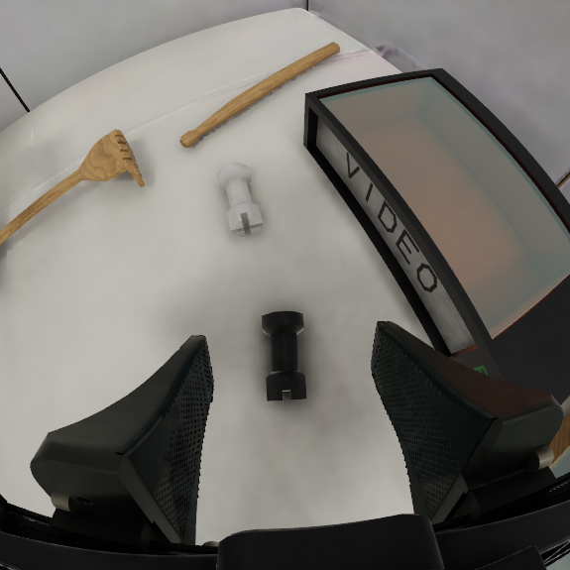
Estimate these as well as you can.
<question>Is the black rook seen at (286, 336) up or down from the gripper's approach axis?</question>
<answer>Down.</answer>
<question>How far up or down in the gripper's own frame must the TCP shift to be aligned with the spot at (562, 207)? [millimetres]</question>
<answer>54 millimetres up.</answer>
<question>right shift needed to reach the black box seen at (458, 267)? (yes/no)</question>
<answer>Yes.</answer>
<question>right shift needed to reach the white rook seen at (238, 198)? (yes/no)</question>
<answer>No.</answer>
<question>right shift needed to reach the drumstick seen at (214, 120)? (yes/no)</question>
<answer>No.</answer>
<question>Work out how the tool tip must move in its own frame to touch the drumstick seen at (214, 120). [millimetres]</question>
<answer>53 millimetres to the left; 92 millimetres up; 175 millimetres forward.</answer>
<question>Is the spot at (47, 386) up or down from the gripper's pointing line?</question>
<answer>Down.</answer>
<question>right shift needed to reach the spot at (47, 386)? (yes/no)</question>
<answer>No.</answer>
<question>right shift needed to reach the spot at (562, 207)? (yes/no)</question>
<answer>Yes.</answer>
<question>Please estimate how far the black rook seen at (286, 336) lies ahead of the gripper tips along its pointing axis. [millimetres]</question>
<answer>About 43 millimetres.</answer>
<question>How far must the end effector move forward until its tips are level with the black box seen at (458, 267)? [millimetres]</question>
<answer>About 37 millimetres.</answer>
